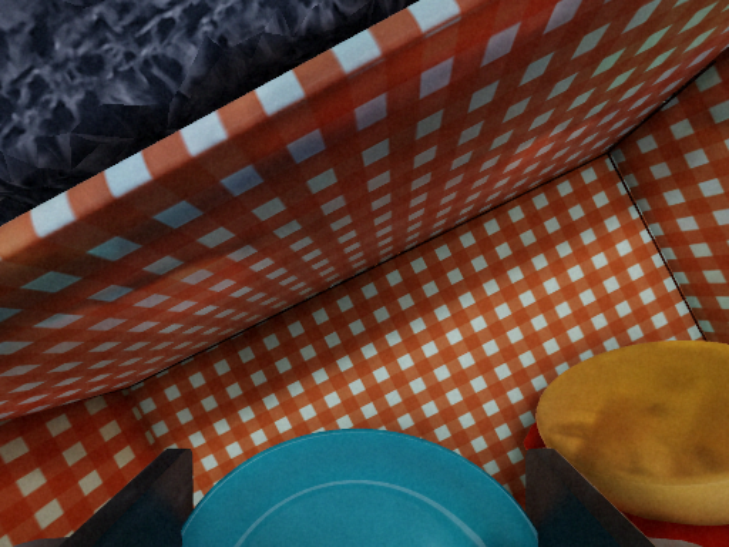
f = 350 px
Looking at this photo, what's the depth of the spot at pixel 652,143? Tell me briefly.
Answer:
The camera is 124 millimeters from the spot at pixel 652,143.
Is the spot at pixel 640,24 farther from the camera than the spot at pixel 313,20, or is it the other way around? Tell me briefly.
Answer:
That would be the spot at pixel 313,20.
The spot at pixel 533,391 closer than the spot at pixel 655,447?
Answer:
no
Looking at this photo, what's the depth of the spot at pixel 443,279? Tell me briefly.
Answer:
Roughly 139 millimeters from the viewpoint.
